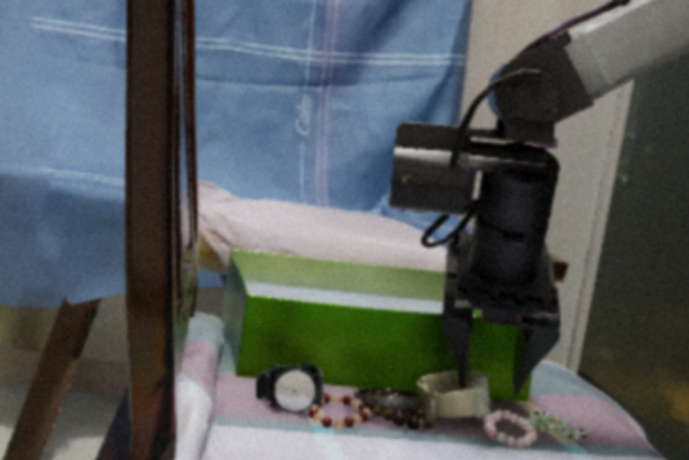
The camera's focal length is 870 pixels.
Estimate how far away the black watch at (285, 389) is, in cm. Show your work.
Physical span: about 5.7 cm
Edges: (256, 391), (322, 387)
Apparent span = sqrt((322 - 256)^2 + (391 - 387)^2) = 66 px
Depth = focal length * physical span / apparent span = 870 * 5.7 / 66 = 75.1 cm
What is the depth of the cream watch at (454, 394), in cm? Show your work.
Physical span: about 5.4 cm
Edges: (423, 394), (487, 394)
Apparent span = 487 - 423 = 64 px
Depth = focal length * physical span / apparent span = 870 * 5.4 / 64 = 73.4 cm
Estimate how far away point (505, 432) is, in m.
0.724
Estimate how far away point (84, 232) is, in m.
1.428
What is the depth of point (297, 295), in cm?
98.2
